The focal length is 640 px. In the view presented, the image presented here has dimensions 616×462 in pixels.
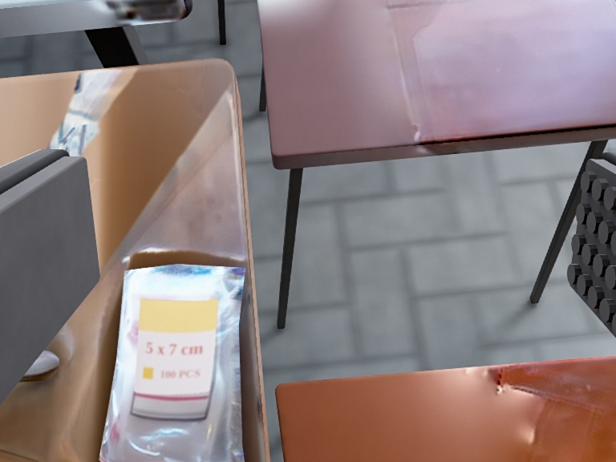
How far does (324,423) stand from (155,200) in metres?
0.220

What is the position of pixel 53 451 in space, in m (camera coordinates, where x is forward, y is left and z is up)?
(0.319, 0.127, -0.110)

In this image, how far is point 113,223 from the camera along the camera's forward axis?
36.9cm

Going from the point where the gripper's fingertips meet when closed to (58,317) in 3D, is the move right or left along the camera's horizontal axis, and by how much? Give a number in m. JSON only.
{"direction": "left", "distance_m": 0.037}

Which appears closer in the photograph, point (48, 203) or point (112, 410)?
point (48, 203)

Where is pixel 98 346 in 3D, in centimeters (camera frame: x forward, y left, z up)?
(34.1, 11.2, -6.1)

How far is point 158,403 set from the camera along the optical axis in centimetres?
31.4

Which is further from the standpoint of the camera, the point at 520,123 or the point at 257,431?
the point at 520,123

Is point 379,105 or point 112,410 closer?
point 112,410

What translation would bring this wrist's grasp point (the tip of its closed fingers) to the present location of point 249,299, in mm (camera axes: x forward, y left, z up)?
(240, 36, -43)

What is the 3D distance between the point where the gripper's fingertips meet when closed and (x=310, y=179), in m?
0.983

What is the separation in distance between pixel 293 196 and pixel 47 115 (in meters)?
0.307

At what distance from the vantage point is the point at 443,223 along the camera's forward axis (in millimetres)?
1052

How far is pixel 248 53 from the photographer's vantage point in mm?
1197

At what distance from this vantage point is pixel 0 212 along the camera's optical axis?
70mm

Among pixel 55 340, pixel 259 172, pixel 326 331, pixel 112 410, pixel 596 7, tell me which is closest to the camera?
pixel 112 410

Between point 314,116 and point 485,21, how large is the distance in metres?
0.201

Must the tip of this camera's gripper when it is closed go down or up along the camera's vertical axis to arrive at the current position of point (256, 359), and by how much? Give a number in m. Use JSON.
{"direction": "down", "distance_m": 0.073}

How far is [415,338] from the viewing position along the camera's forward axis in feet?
3.205

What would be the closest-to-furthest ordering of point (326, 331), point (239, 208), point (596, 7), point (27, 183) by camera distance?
point (27, 183), point (239, 208), point (596, 7), point (326, 331)

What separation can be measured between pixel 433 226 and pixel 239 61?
475mm

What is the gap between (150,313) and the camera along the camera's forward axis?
0.331 m

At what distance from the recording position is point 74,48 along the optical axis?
1208mm

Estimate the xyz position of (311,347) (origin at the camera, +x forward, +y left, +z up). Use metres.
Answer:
(0.973, -0.005, -0.177)

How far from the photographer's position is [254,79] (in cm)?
117.3

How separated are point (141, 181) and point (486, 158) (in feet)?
2.729

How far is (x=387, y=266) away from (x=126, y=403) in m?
0.740
